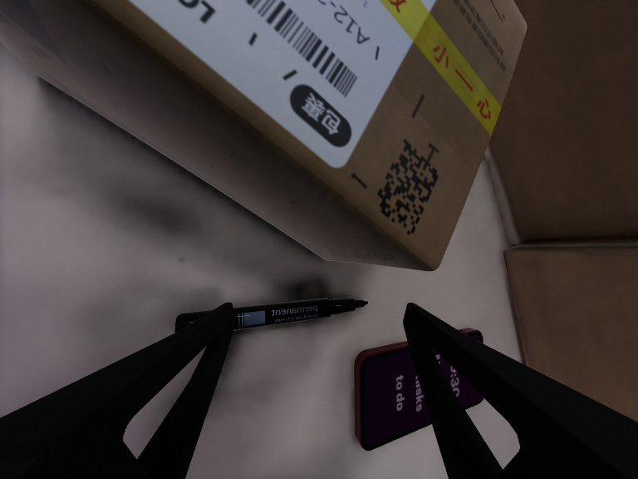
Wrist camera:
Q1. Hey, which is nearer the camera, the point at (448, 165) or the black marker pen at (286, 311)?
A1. The point at (448, 165).

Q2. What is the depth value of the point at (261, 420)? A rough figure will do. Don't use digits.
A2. Fifteen centimetres.

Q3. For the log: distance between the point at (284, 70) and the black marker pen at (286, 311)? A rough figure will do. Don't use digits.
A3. Thirteen centimetres.

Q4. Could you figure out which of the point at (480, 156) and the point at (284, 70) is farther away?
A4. The point at (480, 156).

